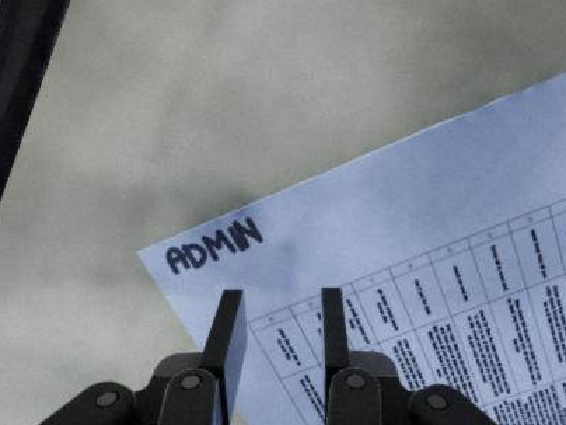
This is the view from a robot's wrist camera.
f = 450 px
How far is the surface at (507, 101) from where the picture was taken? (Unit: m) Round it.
0.15 m
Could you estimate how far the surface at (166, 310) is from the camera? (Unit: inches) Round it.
7 in
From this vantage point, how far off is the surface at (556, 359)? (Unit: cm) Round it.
19 cm
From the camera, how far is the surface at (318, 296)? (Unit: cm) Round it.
18 cm
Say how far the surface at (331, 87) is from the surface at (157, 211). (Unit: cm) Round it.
8 cm
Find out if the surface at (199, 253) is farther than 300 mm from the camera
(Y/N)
N
